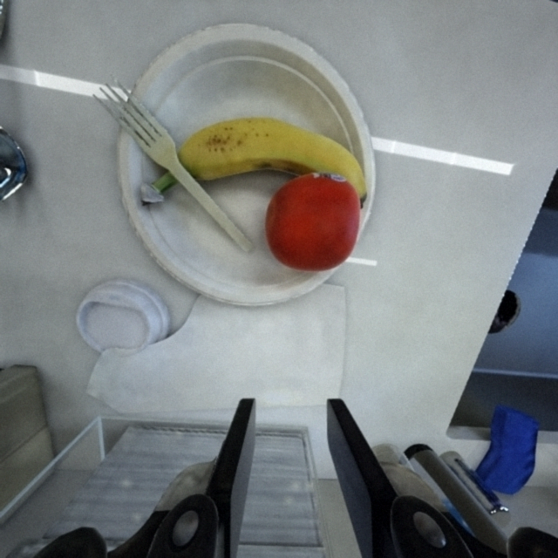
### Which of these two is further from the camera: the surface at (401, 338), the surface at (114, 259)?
Looks like the surface at (401, 338).

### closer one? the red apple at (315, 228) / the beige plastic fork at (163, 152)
the red apple

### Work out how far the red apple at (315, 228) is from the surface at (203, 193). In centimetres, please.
They're about 10.8 centimeters apart.

